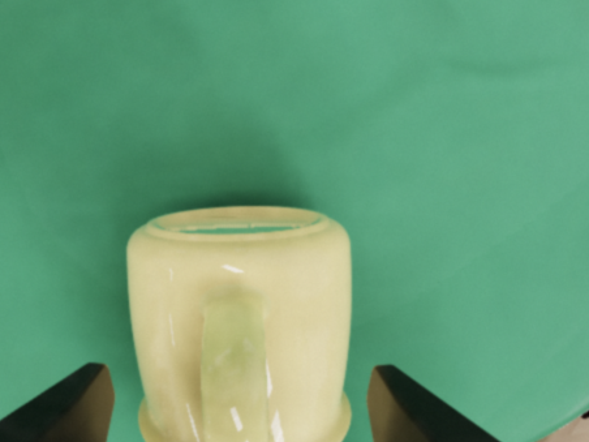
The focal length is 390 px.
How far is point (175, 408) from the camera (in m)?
0.127
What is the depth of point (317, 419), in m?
0.133
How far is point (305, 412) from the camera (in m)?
0.128
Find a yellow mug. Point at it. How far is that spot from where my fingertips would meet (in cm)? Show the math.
Where the fingertips would meet: pixel (239, 388), depth: about 7.9 cm
Yellow mug: pixel (222, 346), depth: about 9.3 cm
Forward = object depth - fingertip depth = 9.3 - 7.9 = 1.4 cm
Right of the fingertips: about -0.5 cm
Down from the fingertips: about -0.6 cm
Straight-line distance = sqrt(forward^2 + right^2 + down^2) = sqrt(1.4^2 + (-0.5)^2 + (-0.6)^2) = 1.6 cm
